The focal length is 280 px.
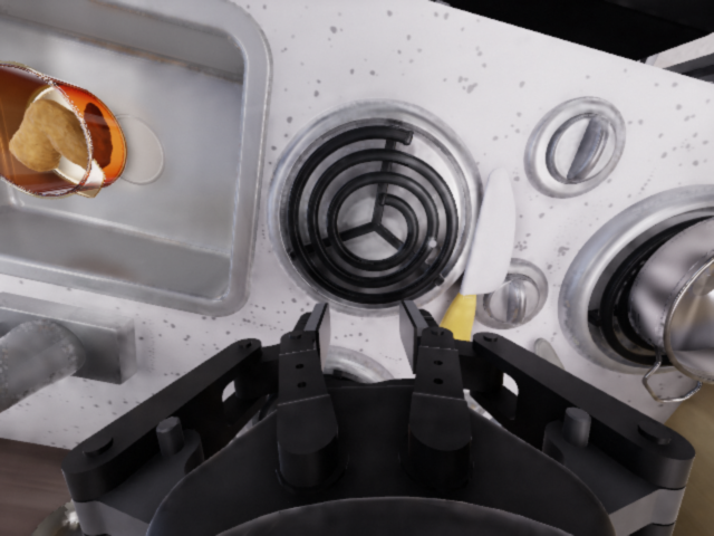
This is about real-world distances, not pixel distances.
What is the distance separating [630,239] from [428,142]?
0.444 feet

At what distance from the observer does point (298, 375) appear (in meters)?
0.078

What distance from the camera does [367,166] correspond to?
6.44 inches

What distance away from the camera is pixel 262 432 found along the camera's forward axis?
67mm

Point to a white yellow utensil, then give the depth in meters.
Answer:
(486, 252), 0.170 meters

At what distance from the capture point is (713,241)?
14.1 centimetres

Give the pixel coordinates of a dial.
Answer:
(587,150)

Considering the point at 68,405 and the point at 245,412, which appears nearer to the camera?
the point at 245,412

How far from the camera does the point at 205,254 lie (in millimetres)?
254

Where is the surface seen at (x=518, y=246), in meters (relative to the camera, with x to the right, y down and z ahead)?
(0.105, -0.014, 0.185)

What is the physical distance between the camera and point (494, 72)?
0.151 metres

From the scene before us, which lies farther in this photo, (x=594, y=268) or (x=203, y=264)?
(x=203, y=264)

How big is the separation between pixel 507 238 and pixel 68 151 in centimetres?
31.6

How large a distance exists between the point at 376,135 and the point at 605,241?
154 millimetres

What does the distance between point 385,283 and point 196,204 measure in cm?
18.5

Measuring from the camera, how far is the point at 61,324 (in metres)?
0.196

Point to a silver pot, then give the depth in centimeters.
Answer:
(674, 319), 17.6 centimeters

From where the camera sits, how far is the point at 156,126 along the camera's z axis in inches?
8.88

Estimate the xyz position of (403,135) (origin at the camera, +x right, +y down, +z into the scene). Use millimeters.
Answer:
(24, -68, 145)

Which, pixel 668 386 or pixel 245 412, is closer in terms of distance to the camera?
pixel 245 412
